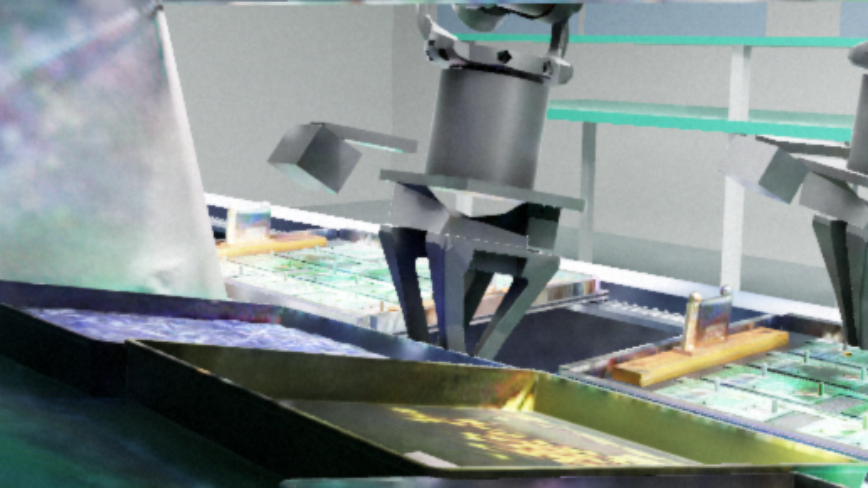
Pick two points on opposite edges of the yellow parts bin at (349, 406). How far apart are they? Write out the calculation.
True span ≈ 24.6 cm
Edge pixels: (138, 402), (861, 460)
Apparent span = √((861 − 138)² + (460 − 402)²) = 725 px
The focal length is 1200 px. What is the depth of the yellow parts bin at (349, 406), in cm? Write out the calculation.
Depth = focal length × true span / apparent span = 1200 × 24.6 / 725 = 40.7 cm
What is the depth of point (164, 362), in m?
0.37
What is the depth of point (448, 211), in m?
0.57
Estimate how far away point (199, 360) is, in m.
0.41
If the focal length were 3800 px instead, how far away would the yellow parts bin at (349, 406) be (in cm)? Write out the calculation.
Depth = focal length × true span / apparent span = 3800 × 24.6 / 725 = 128.9 cm
